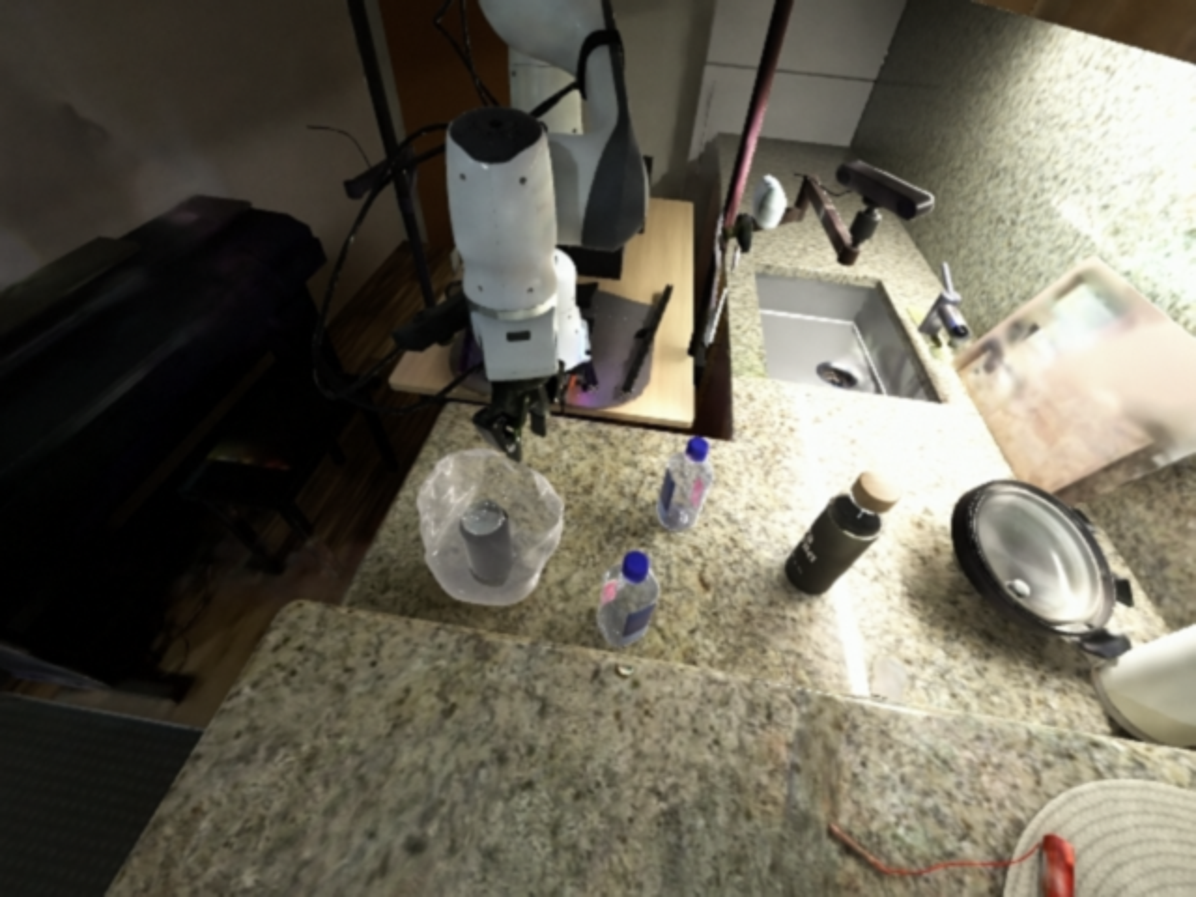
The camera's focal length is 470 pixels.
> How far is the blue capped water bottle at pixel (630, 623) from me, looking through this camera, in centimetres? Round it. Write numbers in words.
fifty-eight centimetres
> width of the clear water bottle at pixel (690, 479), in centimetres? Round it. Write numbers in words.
seven centimetres
